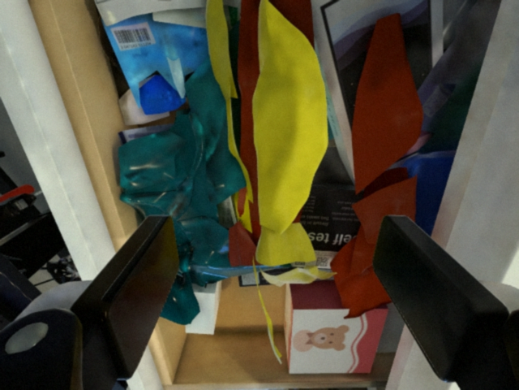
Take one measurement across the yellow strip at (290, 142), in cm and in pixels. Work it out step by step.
True size ≈ 16.2 cm
Edges: (287, 20), (293, 262)
Size in the image = √((293 - 287)² + (262 - 20)²) = 242 px
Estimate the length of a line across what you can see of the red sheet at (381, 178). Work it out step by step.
True size ≈ 28.4 cm
Edges: (361, 315), (403, 41)
Size in the image = √((403 - 361)² + (315 - 41)²) = 277 px
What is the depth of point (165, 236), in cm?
7.3
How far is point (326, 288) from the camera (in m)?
0.331
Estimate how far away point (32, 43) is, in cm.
17.4
